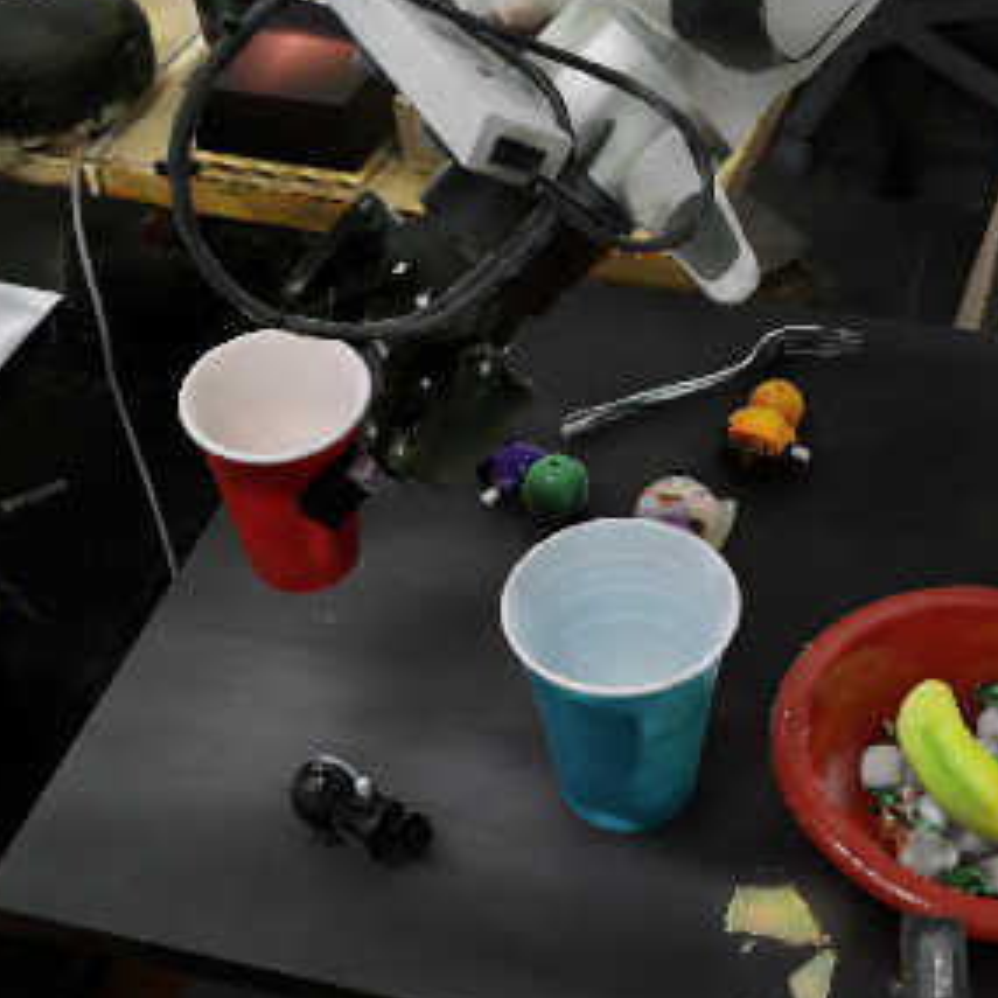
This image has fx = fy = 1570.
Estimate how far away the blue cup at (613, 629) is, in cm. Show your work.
True size ≈ 13.3 cm
Edges: (567, 803), (644, 518)
Size in pixels = √((644 - 567)² + (803 - 518)²) = 295 px
Distance = focal length × true size / size in pixels = 1570 × 13.3 / 295 = 70.8 cm
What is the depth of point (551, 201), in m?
0.499
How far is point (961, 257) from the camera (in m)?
2.207
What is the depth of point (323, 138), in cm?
101.0
